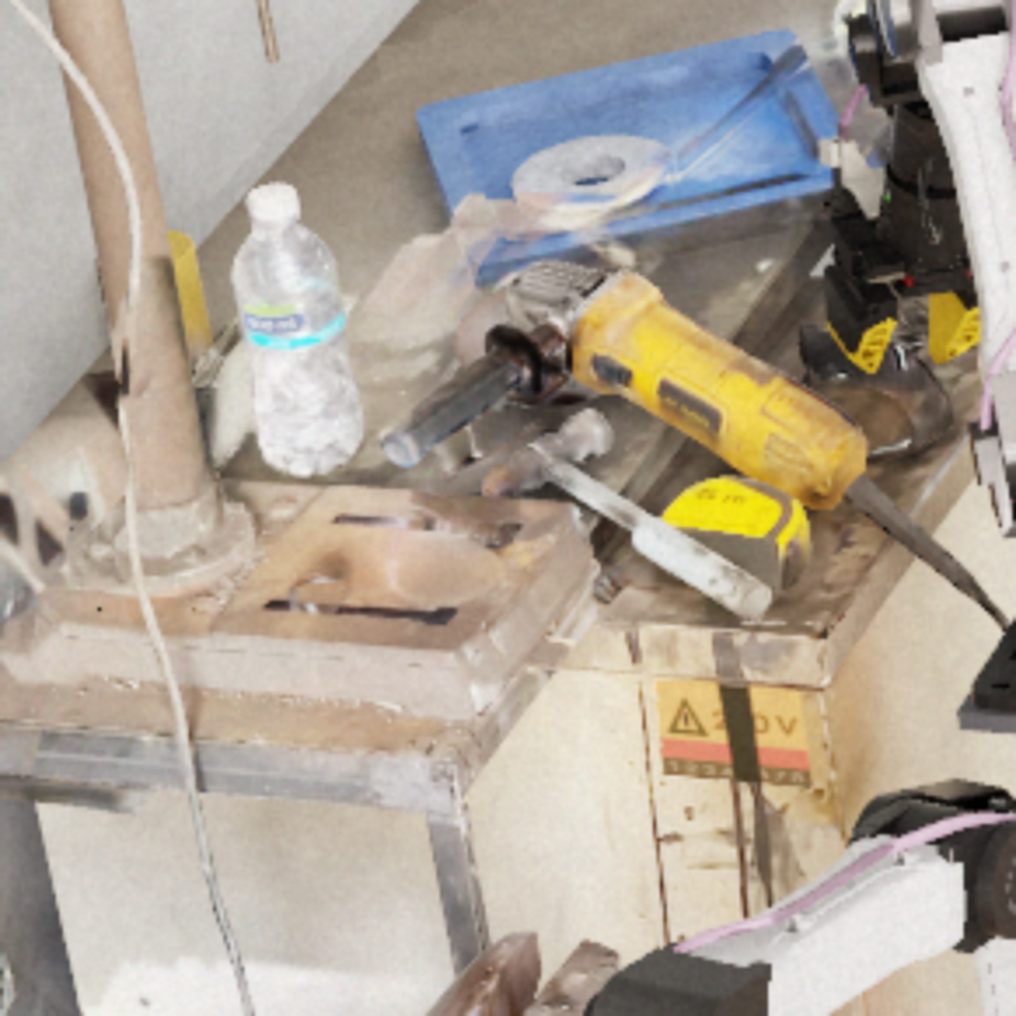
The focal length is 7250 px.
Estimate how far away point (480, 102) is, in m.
4.854
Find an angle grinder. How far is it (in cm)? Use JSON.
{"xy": [762, 424], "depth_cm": 440.2}
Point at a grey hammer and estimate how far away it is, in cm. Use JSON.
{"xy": [574, 445], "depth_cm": 442.3}
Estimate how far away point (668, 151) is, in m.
4.749
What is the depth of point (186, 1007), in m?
4.598
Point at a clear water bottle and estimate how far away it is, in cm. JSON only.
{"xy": [295, 378], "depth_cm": 443.2}
